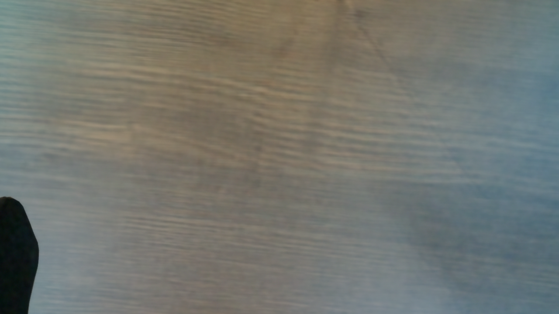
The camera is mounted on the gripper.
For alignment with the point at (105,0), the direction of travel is left.
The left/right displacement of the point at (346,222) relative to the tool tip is 23 millimetres right.
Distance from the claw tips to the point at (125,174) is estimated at 144 millimetres.
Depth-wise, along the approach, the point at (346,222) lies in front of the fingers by 100 millimetres.
